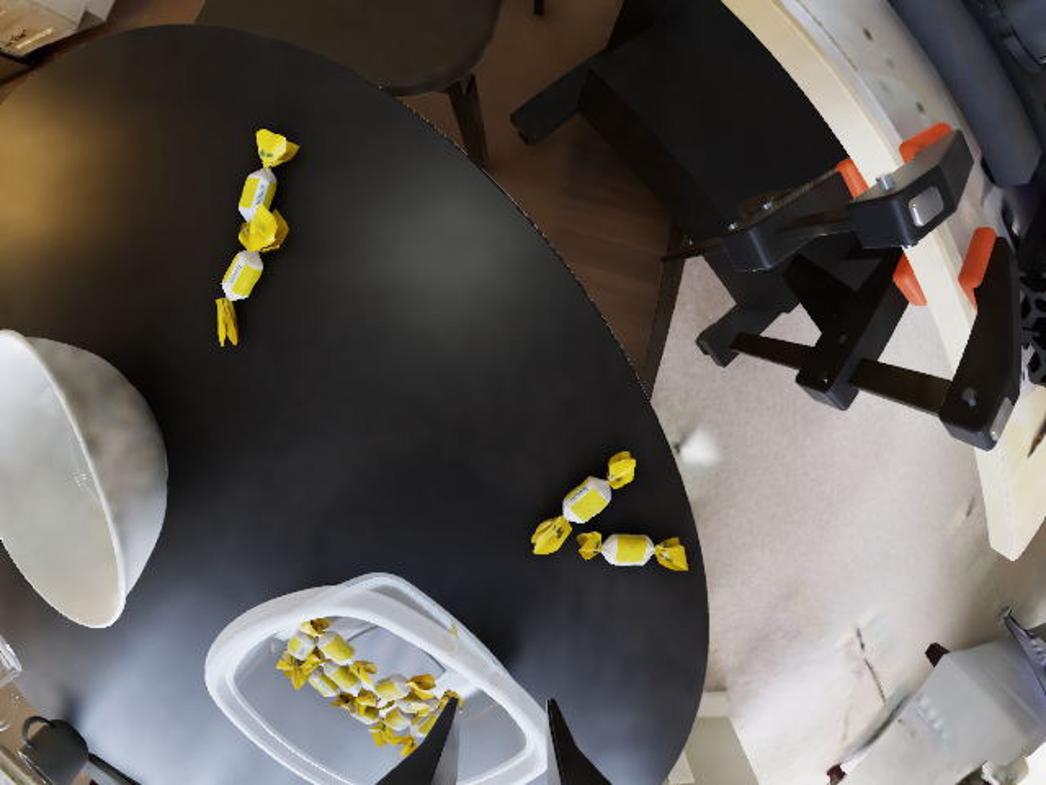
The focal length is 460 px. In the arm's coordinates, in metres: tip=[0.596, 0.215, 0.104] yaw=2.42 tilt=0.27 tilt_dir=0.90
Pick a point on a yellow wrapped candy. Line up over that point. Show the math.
Yellow wrapped candy: at (306, 645)
Going straight down, the gripper lands at: (506, 566)
Offset right in the image ≈ -0.119 m
Offset up in the image ≈ -0.057 m
Image right, in the arm's axes = (cos(yaw), sin(yaw)) = (cos(2.42), sin(2.42)) = (-0.751, 0.661)
Image up, in the arm's axes = (-sin(yaw), cos(yaw)) = (-0.661, -0.751)
Move = offset right · image right + offset up · image up = -0.119 · (-0.751, 0.661) + (-0.057) · (-0.661, -0.751) = (0.127, -0.036) m
Target = tip + move = (0.596, 0.215) + (0.127, -0.036) = (0.723, 0.179) m
Distance to move = √(0.127² + (-0.036)²) = 0.132 m
Already lined up (within 0.02 m)? 0.132 ≥ 0.02, so no
